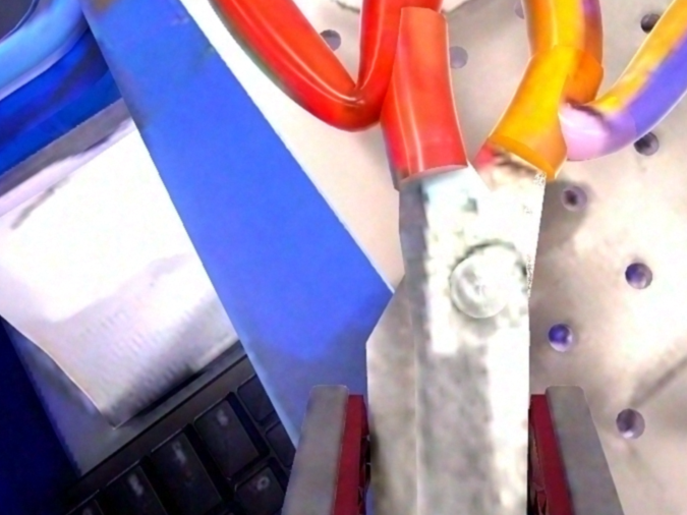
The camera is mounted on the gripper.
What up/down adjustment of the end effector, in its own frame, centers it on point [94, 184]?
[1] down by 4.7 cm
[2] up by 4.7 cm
1

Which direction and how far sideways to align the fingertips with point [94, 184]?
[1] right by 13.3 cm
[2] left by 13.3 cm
2

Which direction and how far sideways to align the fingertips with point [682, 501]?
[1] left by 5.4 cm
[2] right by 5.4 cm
2

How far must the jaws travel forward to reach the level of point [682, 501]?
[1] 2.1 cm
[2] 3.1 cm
2

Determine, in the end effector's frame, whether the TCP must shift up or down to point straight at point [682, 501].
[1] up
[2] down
2

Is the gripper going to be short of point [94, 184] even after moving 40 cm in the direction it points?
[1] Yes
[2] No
2

